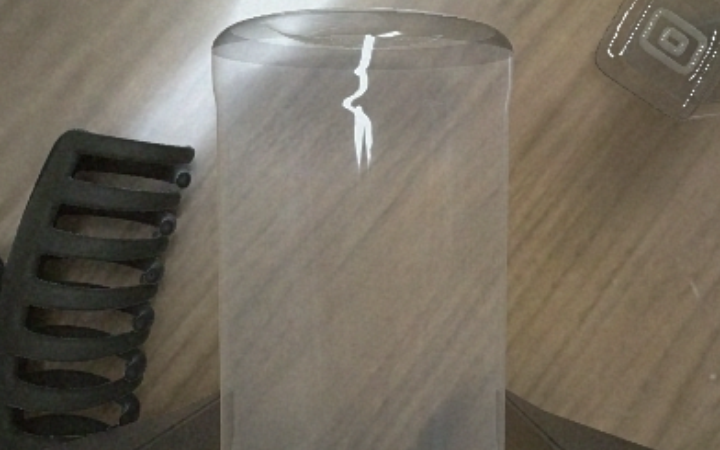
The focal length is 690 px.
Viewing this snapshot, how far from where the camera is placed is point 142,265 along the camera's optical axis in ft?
0.61

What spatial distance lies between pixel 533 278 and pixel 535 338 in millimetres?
19

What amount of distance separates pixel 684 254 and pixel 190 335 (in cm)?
15.5

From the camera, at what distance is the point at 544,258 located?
213mm

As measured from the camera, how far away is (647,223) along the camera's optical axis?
21.6cm

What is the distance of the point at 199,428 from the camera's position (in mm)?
156

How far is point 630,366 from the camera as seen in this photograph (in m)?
0.22

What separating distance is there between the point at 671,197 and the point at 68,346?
17.8 cm

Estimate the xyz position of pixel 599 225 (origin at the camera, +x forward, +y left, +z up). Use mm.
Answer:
(214, -76, 0)

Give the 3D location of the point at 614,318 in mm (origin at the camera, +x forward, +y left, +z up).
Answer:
(219, -81, -30)

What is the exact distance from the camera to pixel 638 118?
0.691 ft

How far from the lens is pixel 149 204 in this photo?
17.3cm

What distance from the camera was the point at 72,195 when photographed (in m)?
0.17
